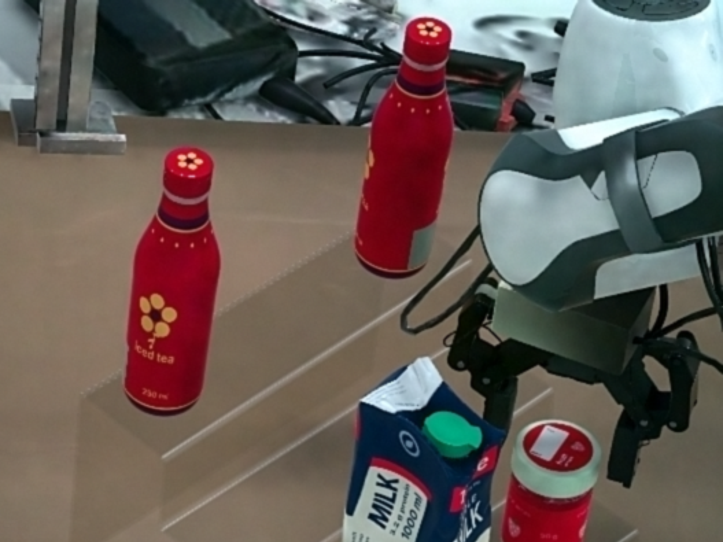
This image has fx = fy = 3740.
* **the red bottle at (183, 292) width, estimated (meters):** 0.05
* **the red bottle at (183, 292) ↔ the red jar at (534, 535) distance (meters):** 0.31
